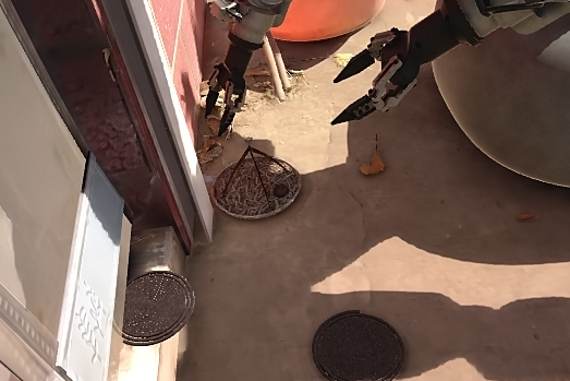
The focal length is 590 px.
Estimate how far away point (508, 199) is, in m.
0.939
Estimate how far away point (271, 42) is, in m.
1.277
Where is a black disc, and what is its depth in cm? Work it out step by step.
Location: (347, 353)
Opposite edges: (314, 335), (402, 367)
Size in the image = sqrt((402 - 314)^2 + (367 - 335)^2) = 94 px
Actual size: about 12.3 cm
Distance from the camera = focal length * actual size / size in the image = 590 * 12.3 / 94 = 77.2 cm
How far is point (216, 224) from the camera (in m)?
1.020
